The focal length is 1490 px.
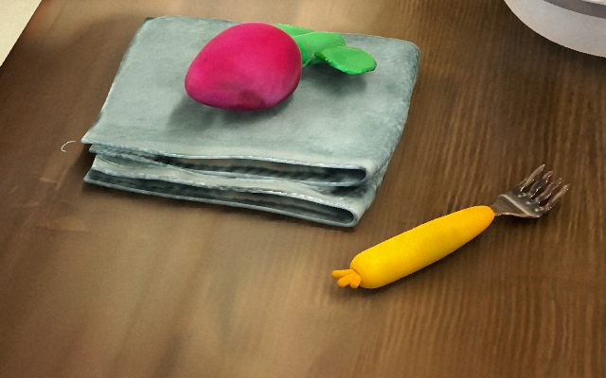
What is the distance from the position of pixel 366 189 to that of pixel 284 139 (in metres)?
0.05

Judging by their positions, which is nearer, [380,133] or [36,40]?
[380,133]

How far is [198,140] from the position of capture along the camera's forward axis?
82.2 centimetres

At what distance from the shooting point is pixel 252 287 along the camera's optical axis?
2.494 ft

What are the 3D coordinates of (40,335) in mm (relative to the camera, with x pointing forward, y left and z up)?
(730, 129, -72)

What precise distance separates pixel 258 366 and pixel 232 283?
6.2 centimetres

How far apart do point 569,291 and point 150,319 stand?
0.699ft

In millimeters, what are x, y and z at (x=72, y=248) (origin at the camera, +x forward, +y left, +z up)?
(784, 121, -31)

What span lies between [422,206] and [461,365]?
12.5cm

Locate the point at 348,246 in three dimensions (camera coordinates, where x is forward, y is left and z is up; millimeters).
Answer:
(788, -24, -30)

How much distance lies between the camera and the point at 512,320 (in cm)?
74.2

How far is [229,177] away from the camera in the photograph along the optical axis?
0.81 metres

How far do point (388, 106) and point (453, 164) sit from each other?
0.162 feet

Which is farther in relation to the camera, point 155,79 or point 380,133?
point 155,79

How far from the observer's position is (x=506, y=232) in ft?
2.62

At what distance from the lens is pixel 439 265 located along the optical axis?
0.78 meters

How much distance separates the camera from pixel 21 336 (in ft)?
2.39

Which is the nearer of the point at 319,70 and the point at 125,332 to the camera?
the point at 125,332

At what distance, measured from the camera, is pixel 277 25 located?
899 millimetres

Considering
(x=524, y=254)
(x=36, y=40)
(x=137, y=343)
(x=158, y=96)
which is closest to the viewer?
(x=137, y=343)

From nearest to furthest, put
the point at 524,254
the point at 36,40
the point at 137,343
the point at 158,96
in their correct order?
the point at 137,343 < the point at 524,254 < the point at 158,96 < the point at 36,40

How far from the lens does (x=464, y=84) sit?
913mm

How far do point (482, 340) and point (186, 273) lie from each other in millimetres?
156
